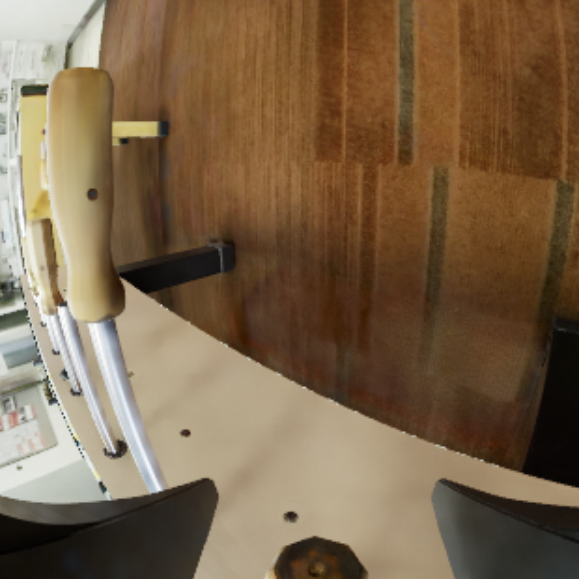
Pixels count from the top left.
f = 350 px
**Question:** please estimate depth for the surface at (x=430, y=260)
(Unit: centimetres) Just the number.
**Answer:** 86.0

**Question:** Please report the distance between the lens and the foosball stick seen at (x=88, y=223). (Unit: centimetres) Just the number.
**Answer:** 14.4

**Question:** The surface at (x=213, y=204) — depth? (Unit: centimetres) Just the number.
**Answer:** 146.0

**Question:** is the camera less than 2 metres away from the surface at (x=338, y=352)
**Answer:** yes

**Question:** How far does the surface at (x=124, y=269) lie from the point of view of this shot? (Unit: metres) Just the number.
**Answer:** 1.146

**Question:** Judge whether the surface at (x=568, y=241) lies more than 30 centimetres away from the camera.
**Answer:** yes

